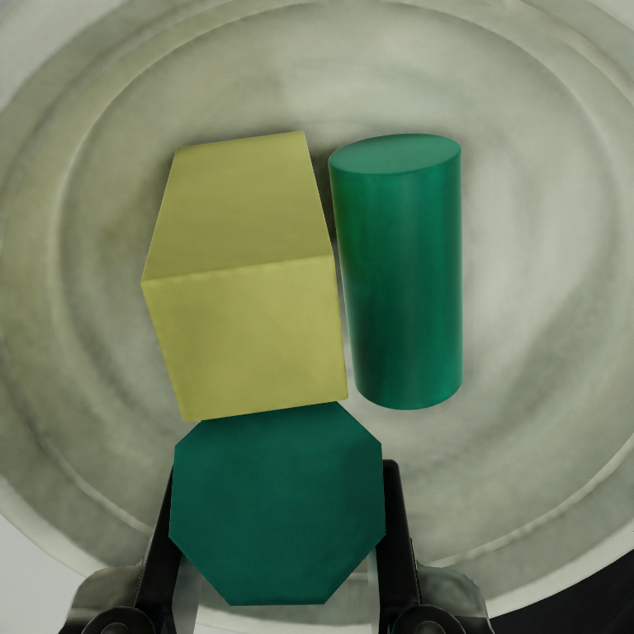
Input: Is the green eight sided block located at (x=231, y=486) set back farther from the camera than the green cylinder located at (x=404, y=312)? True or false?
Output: false
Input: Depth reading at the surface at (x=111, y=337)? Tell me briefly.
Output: About 15.7 centimetres.
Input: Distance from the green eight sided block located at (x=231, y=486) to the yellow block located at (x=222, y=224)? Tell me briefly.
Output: Somewhere around 4.5 centimetres.
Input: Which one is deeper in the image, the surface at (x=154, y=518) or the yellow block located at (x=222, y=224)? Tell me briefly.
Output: Farther: the surface at (x=154, y=518)
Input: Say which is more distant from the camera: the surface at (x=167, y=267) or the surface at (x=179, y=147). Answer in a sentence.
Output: It's the surface at (x=179, y=147).
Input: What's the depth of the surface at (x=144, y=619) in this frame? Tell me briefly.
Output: 10.1 centimetres from the camera.
